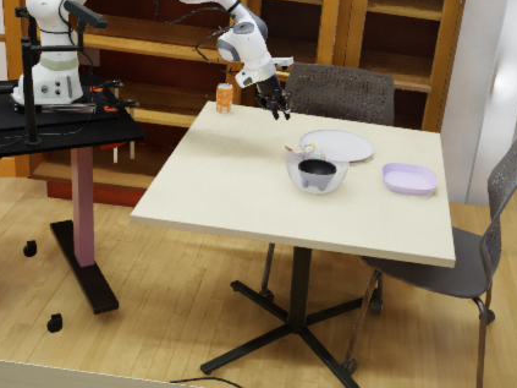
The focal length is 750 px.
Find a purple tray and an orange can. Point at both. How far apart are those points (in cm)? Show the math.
Purple tray: pixel (406, 175), depth ≈ 250.9 cm
Orange can: pixel (223, 92), depth ≈ 274.3 cm
Difference across the image ≈ 72.4 cm
Depth difference = 274.3 − 250.9 = 23.4 cm
Total distance = √(difference across the image² + depth difference²) = √(72.4² + 23.4²) = 76.1 cm
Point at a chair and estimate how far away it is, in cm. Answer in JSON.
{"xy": [468, 264], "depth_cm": 263.9}
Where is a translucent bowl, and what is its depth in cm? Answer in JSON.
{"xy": [318, 184], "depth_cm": 225.3}
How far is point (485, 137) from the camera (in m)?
3.754
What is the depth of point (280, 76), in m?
3.076
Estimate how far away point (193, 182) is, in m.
2.268
